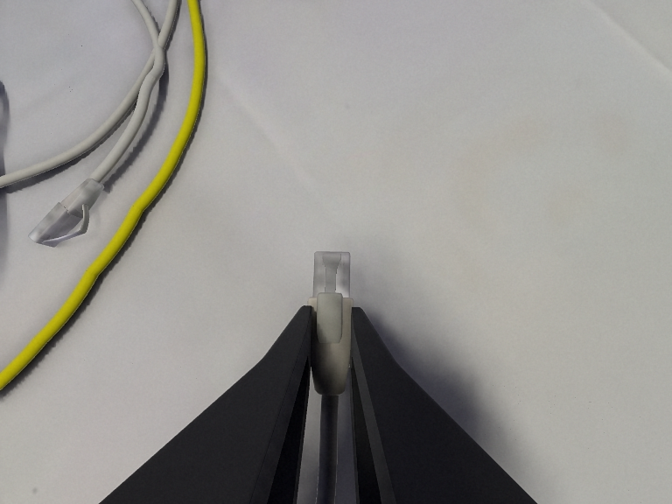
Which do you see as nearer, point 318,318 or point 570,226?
point 318,318

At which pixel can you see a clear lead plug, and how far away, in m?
[45, 230], 0.165 m

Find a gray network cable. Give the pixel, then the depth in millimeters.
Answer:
(330, 443), 102 millimeters

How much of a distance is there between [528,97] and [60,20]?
0.893ft

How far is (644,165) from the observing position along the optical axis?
17.8 cm

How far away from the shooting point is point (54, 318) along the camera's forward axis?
0.161 m

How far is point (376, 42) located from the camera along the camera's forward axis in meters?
0.196

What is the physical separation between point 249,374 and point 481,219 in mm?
146

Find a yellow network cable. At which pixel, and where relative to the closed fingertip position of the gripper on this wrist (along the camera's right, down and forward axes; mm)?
(59, 324), offset (-128, 12, 52)

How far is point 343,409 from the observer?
0.521 feet

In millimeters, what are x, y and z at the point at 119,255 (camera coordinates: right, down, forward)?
(-110, 2, 175)

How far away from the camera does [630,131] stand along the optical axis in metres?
0.182

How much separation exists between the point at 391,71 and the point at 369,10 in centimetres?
4.1

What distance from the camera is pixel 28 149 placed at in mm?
188

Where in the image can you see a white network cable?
[97, 172]

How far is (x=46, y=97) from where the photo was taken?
19.4 cm

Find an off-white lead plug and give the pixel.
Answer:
[331,380]

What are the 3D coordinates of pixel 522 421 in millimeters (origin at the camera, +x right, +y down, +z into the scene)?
(85, 77, 156)

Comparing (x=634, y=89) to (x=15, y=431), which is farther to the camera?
(x=634, y=89)

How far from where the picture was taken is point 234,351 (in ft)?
0.541

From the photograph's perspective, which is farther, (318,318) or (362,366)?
(318,318)
